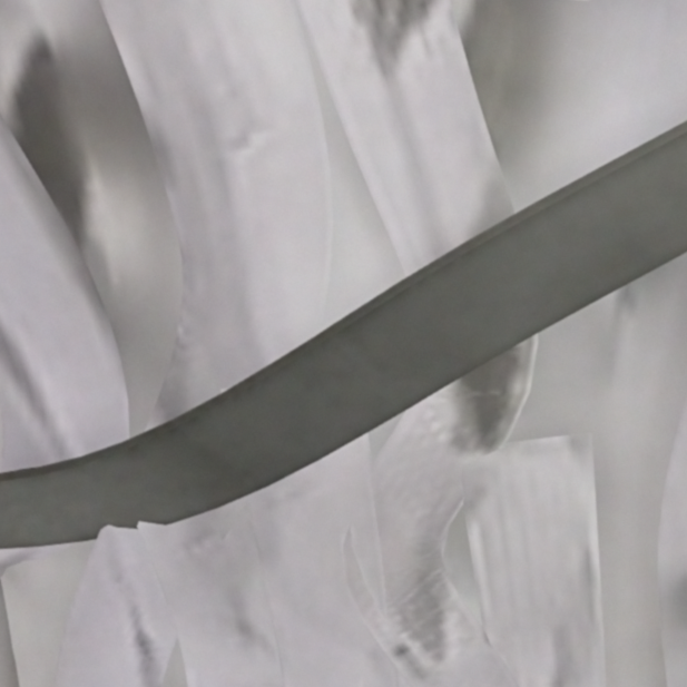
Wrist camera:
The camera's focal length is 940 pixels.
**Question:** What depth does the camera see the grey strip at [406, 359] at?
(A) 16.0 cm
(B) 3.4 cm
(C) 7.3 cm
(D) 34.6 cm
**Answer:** (C) 7.3 cm

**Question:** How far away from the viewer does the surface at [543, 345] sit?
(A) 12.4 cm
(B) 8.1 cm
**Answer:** (B) 8.1 cm

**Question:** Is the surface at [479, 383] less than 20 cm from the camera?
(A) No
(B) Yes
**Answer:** (B) Yes

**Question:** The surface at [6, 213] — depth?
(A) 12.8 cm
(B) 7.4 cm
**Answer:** (B) 7.4 cm

